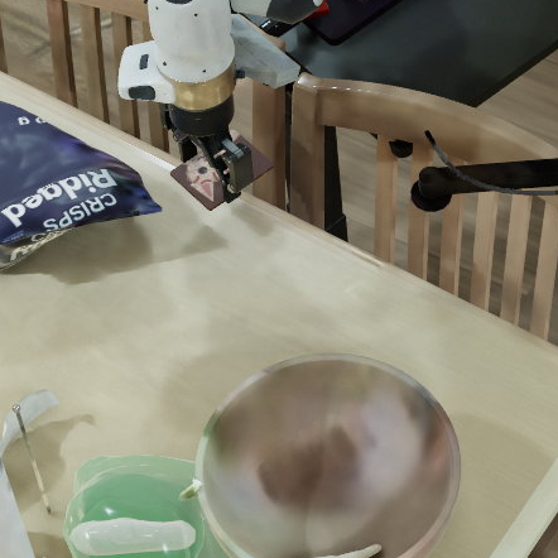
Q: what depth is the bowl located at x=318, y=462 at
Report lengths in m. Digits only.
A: 2.28
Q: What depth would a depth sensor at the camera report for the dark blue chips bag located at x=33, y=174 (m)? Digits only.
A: 2.47
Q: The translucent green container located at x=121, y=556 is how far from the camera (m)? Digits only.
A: 2.07
